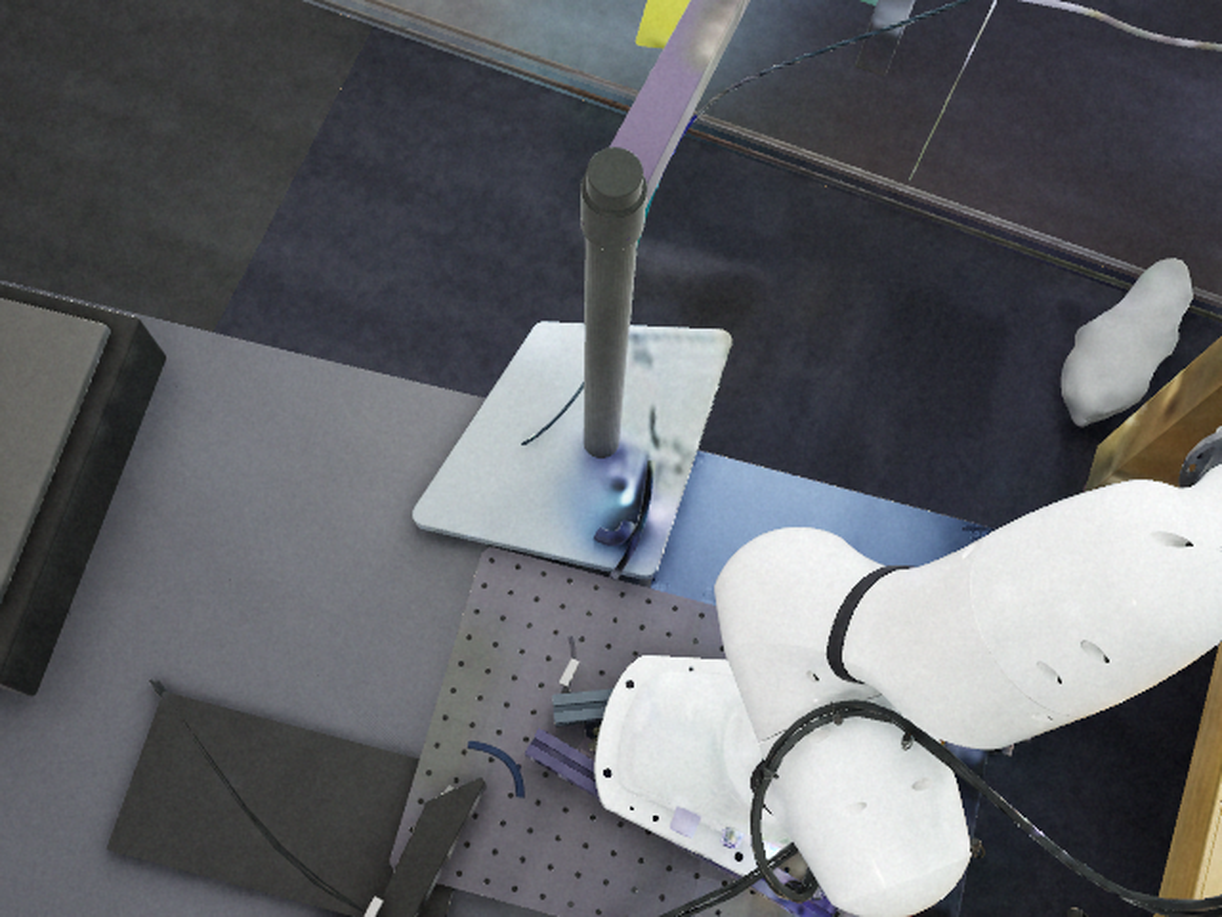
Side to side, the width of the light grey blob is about 0.12 m.
